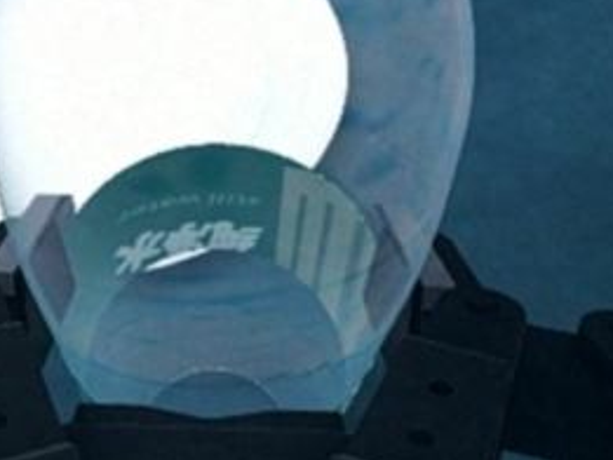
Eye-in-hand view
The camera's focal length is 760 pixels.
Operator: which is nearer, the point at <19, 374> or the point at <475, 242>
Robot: the point at <19, 374>
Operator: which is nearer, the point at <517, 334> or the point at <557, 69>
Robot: the point at <517, 334>
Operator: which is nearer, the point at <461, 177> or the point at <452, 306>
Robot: the point at <452, 306>
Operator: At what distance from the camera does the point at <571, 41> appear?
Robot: 0.346 m
